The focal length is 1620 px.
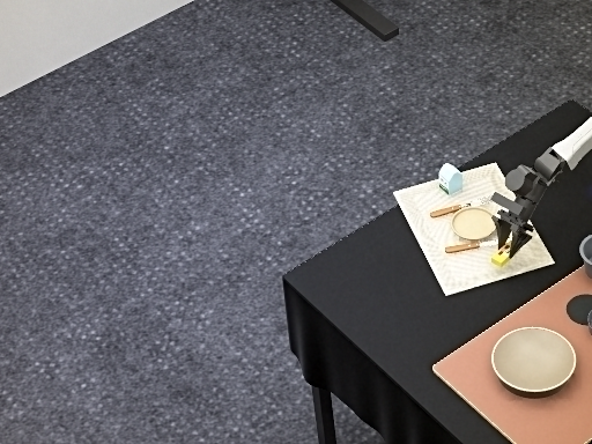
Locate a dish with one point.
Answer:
[537, 368]

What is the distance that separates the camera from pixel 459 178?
4.449m

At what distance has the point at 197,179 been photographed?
224.11 inches

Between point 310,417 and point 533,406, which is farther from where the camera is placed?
point 310,417

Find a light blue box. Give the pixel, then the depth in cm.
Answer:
[453,178], 443.4 cm

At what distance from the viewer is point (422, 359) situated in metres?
4.073

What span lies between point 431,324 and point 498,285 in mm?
219

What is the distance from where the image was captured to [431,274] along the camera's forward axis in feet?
14.017

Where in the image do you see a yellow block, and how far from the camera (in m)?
(500,259), 4.204 m

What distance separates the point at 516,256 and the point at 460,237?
0.159 m

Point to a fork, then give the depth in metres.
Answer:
(434,214), 4.409 metres

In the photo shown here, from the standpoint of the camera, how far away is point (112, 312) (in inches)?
207.98

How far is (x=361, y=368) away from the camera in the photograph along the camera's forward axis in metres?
4.153

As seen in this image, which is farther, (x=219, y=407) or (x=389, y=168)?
(x=389, y=168)

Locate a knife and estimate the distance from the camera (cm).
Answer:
[474, 245], 431.4 cm

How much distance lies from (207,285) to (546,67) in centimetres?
156.2

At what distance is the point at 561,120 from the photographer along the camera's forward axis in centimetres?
464.8

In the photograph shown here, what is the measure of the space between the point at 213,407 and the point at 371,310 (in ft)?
3.120

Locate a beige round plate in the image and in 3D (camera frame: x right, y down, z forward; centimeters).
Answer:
[480,223], at (49.7, 0.5, 437.6)

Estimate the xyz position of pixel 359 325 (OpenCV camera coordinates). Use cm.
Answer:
(16.2, 26.6, 417.0)

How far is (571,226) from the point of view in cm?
435.2

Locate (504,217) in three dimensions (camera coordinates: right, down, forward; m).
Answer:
(0.533, -0.010, 4.148)

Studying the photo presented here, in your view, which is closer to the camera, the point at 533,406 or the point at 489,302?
the point at 533,406
